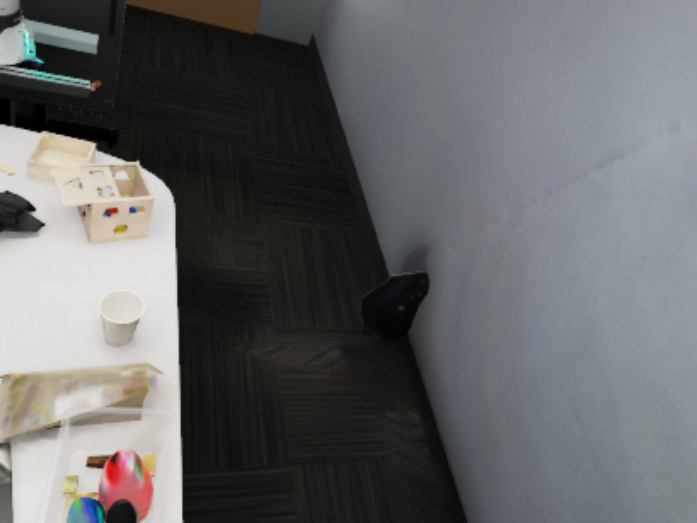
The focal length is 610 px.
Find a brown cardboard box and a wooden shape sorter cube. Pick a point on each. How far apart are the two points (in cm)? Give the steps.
Brown cardboard box: at (94, 387), depth ≈ 119.1 cm
Wooden shape sorter cube: at (70, 195), depth ≈ 142.2 cm
Gap in the image plane ≈ 42.4 cm
Depth gap = 142.2 - 119.1 = 23.1 cm
Straight-line distance = √(gap in the image plane² + depth gap²) = √(42.4² + 23.1²) = 48.3 cm
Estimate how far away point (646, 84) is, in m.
1.584
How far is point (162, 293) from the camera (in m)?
1.490
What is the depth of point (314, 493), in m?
2.093
